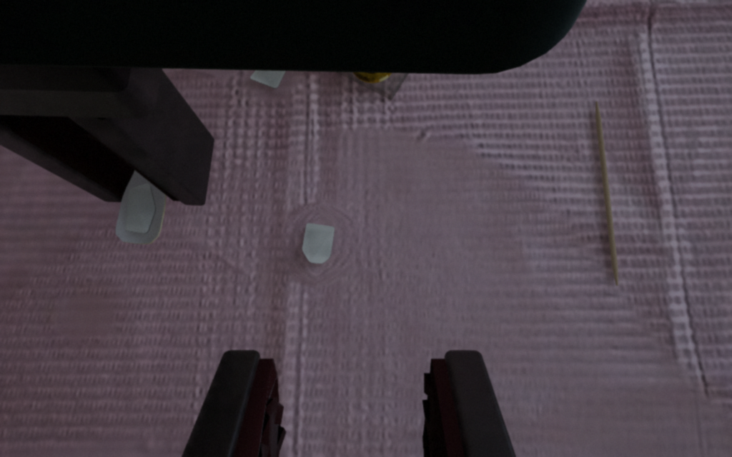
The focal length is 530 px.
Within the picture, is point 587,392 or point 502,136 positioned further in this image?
point 502,136

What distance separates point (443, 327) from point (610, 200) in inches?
2.68

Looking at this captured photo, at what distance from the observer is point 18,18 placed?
0.039 meters

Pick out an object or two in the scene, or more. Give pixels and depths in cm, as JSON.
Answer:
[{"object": "small wooden stick", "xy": [603, 171], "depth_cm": 17.2}]

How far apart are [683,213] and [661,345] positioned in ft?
0.141

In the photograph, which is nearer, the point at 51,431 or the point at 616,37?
the point at 51,431

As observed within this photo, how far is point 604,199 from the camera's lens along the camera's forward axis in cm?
17.2

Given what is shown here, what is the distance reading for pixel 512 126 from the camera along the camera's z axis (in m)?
0.180

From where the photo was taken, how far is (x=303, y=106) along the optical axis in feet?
0.608

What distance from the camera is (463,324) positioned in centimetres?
16.4

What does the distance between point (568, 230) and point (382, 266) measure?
0.060 m

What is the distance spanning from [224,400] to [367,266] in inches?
4.03

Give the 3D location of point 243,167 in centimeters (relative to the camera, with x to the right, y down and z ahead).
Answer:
(-4.1, -2.1, 18.1)

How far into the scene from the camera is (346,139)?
0.595ft

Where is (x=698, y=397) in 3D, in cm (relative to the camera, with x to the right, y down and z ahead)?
(9.6, 4.9, 15.5)

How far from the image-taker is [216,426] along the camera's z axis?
0.216 feet

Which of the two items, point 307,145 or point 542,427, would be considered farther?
point 307,145

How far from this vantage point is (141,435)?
0.525 feet
